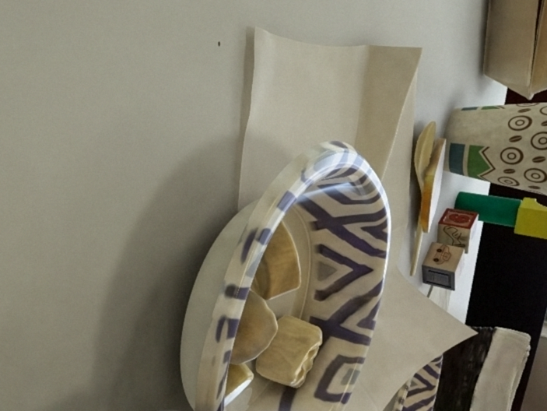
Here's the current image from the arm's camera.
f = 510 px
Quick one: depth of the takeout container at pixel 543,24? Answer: 49.5cm
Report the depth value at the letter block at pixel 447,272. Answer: 49.6cm
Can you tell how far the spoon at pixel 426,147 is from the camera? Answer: 42.3cm
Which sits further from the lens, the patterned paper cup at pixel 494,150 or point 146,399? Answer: the patterned paper cup at pixel 494,150
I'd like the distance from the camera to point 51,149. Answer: 12.9cm
